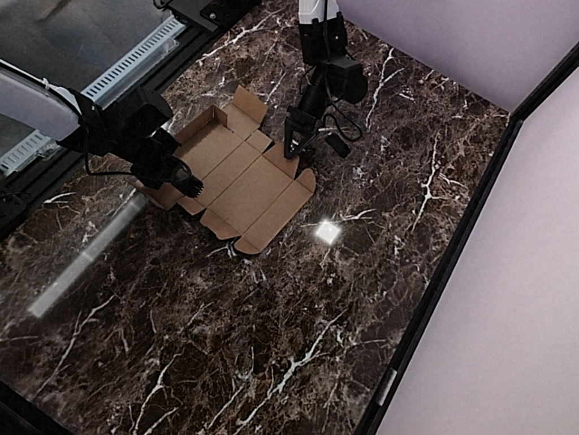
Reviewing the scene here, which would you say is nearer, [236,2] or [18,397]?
[18,397]

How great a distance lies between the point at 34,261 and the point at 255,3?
0.82 meters

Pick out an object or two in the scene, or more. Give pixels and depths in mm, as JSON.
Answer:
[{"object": "brown cardboard box", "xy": [267, 198], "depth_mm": 922}]

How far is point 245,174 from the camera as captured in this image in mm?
937

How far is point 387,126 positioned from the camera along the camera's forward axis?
1055 mm

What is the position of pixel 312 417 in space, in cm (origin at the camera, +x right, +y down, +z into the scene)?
(4.0, 33.8, 76.0)

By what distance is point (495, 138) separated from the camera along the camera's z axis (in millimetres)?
1090

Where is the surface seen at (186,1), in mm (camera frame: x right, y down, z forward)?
(-254, -533, 1106)

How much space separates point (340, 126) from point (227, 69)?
0.980 feet

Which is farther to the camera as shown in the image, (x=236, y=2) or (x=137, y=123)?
(x=236, y=2)

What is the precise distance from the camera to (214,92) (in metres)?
1.02

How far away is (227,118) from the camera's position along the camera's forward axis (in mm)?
952

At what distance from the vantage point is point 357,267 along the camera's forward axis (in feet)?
2.92

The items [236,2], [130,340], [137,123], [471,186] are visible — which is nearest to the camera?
[137,123]

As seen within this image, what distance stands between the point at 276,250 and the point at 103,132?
37.9 cm

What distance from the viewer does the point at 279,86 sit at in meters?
1.06

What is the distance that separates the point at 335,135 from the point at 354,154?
0.12 metres

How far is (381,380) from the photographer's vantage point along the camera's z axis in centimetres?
82.1
